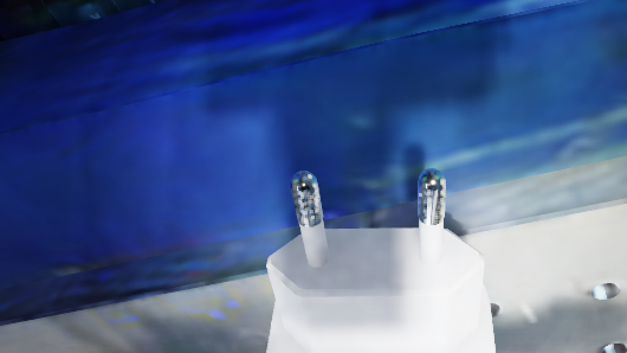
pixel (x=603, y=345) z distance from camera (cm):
14.0
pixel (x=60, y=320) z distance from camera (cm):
15.2
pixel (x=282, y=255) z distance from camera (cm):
10.3
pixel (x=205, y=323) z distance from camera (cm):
14.8
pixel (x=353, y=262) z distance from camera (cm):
10.0
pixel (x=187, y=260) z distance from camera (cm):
14.4
